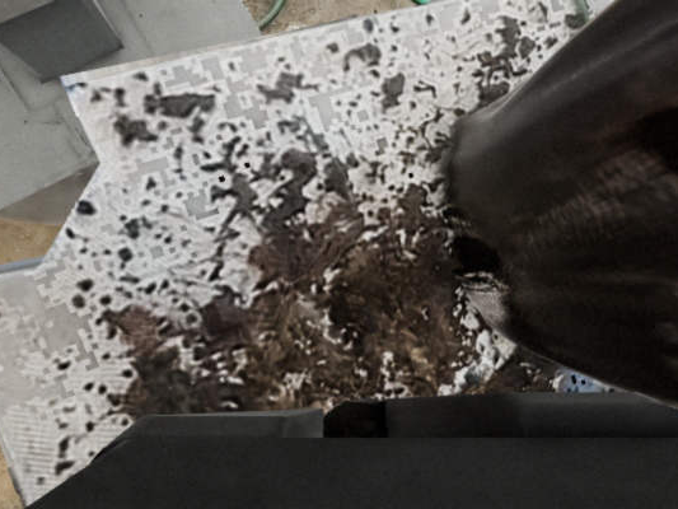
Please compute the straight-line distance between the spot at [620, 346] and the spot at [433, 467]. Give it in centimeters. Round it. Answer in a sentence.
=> The distance of the spot at [620, 346] from the spot at [433, 467] is about 16 centimeters.
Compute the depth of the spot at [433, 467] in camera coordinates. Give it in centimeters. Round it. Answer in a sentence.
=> The distance from the camera to the spot at [433, 467] is 3 centimeters.
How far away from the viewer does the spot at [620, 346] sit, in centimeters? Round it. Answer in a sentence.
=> The estimated depth of the spot at [620, 346] from the camera is 15 centimeters.
